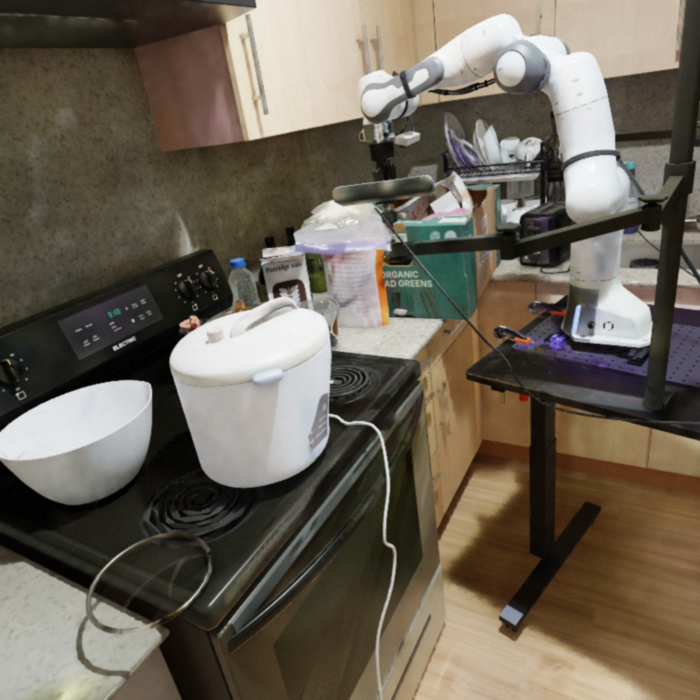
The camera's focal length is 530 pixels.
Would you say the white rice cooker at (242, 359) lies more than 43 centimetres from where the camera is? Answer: yes
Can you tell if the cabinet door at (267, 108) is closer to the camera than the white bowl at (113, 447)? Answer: no
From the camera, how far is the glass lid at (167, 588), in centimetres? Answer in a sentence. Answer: The glass lid at (167, 588) has a depth from the camera of 73 centimetres.
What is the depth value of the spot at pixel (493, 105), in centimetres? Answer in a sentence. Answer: The distance from the camera to the spot at pixel (493, 105) is 226 centimetres.
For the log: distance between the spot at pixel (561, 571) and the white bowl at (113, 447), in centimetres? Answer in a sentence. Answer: The direct distance between the spot at pixel (561, 571) and the white bowl at (113, 447) works out to 152 centimetres.
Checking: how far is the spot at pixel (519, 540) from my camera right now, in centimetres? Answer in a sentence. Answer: The spot at pixel (519, 540) has a depth from the camera of 193 centimetres.
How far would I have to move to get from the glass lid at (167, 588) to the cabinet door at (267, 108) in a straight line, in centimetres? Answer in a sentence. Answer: The estimated distance from the cabinet door at (267, 108) to the glass lid at (167, 588) is 104 centimetres.
